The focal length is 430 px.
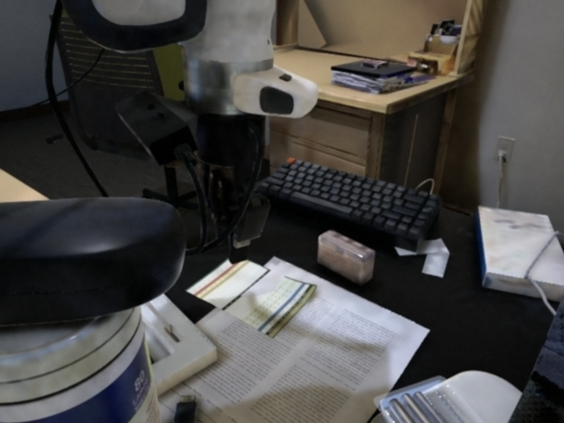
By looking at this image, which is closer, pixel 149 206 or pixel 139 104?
pixel 149 206

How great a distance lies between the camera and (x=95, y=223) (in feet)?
0.729

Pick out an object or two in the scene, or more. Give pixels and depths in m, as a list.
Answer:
- paper slip (436, 267): 0.621 m
- black glasses case (55, 264): 0.201 m
- gray keyboard (356, 213): 0.695 m
- printed sheet (272, 264): 0.611 m
- striped printed card (269, 308): 0.535 m
- small rectangular box (341, 258): 0.589 m

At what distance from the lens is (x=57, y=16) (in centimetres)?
36.5

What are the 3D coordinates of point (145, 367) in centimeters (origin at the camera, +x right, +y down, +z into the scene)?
(-8.8, 10.1, 27.6)

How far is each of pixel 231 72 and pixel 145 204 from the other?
0.180 meters

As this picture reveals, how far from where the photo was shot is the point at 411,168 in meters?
1.881

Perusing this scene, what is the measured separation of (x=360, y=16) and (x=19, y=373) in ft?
7.327

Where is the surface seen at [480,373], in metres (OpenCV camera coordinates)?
(0.205, 0.168, 0.443)

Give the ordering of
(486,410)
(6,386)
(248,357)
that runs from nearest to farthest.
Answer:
(6,386), (486,410), (248,357)

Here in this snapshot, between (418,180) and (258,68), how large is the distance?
5.653 ft

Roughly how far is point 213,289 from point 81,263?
37.5 centimetres

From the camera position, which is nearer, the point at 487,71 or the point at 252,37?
the point at 252,37

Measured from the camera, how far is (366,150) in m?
1.532

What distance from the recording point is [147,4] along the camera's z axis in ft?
1.082

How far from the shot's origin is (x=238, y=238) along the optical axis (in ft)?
1.487

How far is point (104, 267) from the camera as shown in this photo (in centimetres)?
20.7

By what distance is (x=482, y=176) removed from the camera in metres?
2.023
